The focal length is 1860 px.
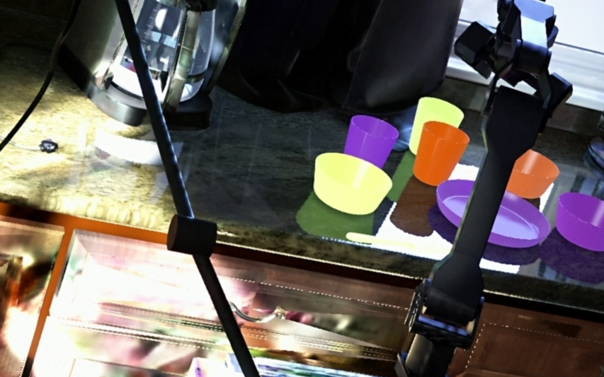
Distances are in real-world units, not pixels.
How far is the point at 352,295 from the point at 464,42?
0.429 metres

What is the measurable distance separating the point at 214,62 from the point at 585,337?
27.84 inches

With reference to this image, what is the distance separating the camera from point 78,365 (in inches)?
105.46

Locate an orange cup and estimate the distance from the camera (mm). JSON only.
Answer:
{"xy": [434, 159], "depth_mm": 2909}

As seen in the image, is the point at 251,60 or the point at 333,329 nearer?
the point at 333,329

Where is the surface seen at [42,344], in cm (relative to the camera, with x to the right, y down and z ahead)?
(-36.9, 22.1, 264.3)

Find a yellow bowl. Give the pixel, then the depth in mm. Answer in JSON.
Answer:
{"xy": [339, 172], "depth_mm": 2816}

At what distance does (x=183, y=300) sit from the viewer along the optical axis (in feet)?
8.699

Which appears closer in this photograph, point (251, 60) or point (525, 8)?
point (525, 8)

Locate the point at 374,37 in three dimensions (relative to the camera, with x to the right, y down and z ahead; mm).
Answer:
(118, -247, 3042)

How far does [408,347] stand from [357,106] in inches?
18.52

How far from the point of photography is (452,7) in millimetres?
3067

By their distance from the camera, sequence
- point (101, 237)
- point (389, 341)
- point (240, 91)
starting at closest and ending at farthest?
point (101, 237) → point (389, 341) → point (240, 91)

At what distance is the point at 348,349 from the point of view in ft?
9.038

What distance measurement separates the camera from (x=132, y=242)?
2.598 m

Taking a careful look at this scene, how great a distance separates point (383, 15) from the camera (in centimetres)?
303.9

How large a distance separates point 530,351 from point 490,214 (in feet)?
1.446

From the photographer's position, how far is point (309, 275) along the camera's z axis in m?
2.678

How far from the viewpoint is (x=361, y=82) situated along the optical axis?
119.72 inches
